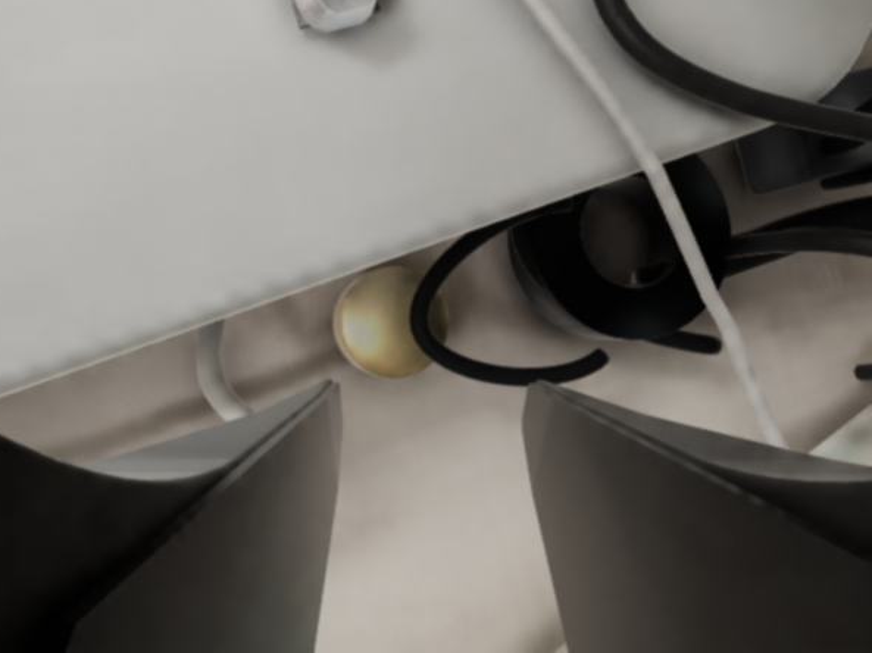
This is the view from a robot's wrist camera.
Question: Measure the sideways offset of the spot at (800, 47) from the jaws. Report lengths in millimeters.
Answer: Close to 88 mm right.

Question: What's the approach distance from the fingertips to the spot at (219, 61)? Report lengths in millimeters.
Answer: Around 56 mm to go.

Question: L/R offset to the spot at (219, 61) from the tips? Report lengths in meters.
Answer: 0.041 m left, roughly.

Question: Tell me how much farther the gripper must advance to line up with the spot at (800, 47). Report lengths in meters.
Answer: 0.083 m from the fingertips.

